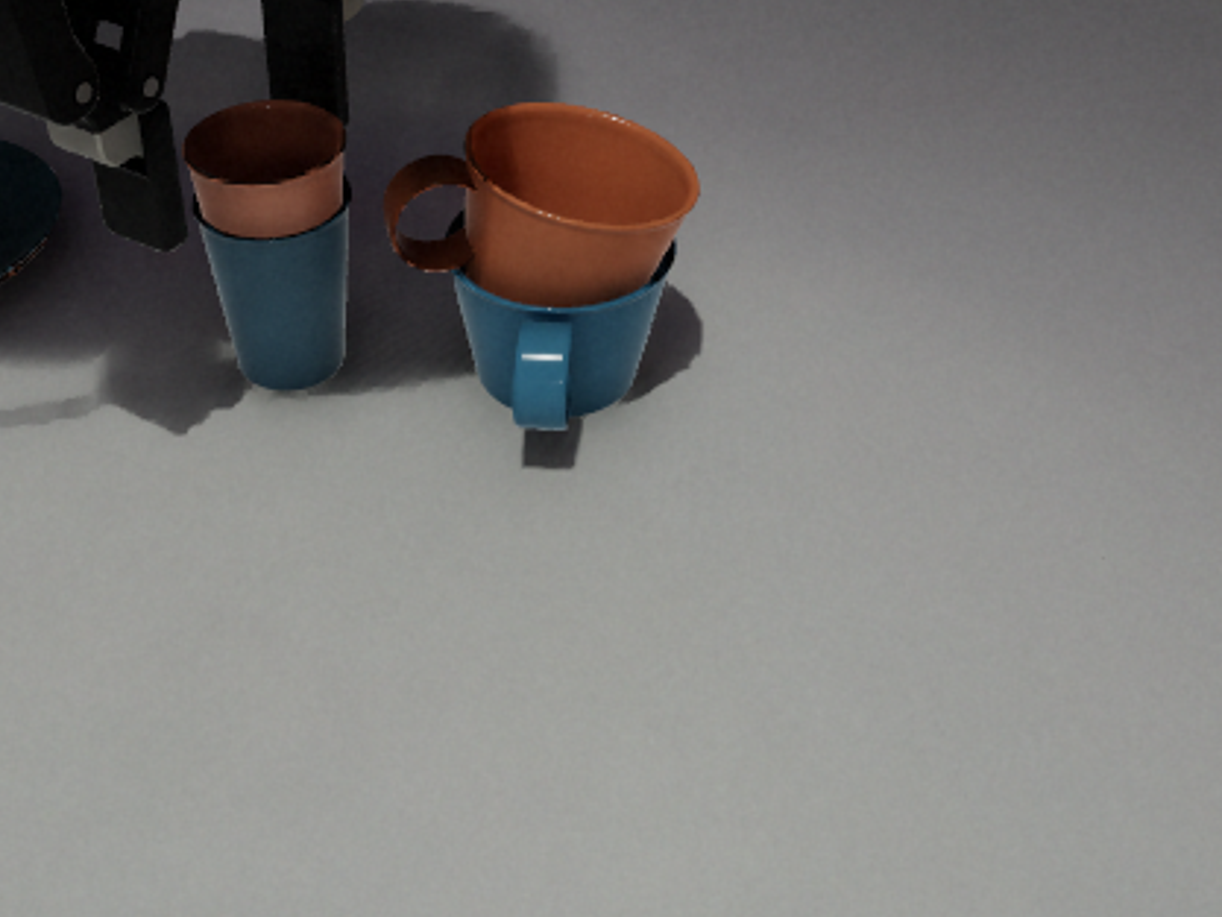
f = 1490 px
Q: I'm curious how wide the orange cup at (291, 171) is.
A: 37mm
B: 17mm
C: 176mm
D: 81mm
A: A
